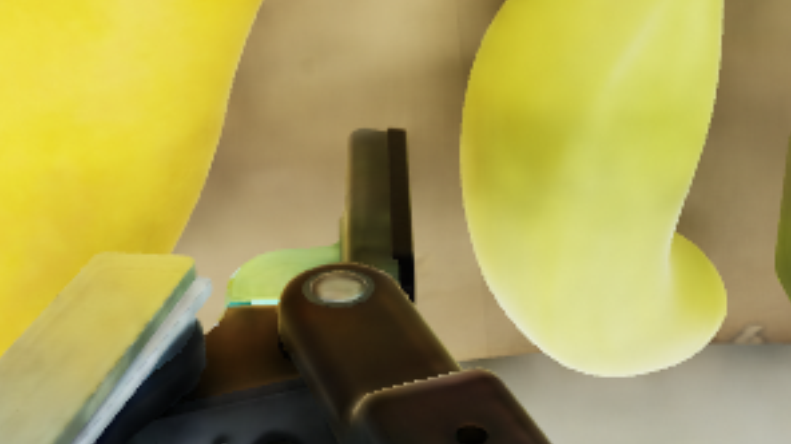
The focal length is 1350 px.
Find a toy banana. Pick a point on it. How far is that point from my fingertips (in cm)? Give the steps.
Where the fingertips would meet: at (590, 176), depth ≈ 17.3 cm
Toy banana: at (629, 135), depth ≈ 15.5 cm
Forward = object depth - fingertip depth = 15.5 - 17.3 = -1.8 cm
Right of the fingertips ≈ 0.1 cm
Down from the fingertips ≈ -0.5 cm
Distance = √(forward² + right² + down²) = √((-1.8)² + 0.1² + (-0.5)²) = 1.9 cm
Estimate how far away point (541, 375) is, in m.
0.243
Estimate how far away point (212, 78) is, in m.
0.150
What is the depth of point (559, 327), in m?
0.180
